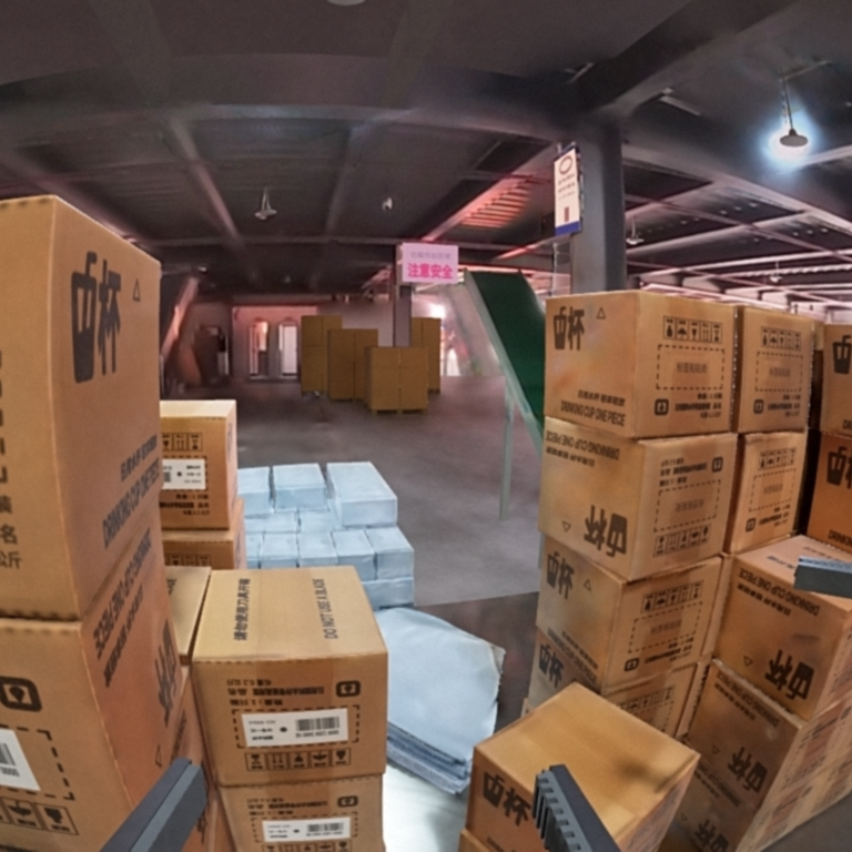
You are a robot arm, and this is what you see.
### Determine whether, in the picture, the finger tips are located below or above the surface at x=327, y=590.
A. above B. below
B

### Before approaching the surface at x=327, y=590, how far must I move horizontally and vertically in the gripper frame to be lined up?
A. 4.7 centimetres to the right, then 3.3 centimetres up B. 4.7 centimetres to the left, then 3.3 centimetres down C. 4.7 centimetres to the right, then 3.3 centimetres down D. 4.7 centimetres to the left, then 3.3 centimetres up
B

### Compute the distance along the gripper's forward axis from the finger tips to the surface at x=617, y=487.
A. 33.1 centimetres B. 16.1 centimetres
A

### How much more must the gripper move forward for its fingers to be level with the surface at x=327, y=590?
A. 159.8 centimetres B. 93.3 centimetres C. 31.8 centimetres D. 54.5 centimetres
C

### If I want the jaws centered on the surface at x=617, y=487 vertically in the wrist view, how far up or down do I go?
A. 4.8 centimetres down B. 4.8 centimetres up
B

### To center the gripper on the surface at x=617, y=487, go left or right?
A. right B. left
A

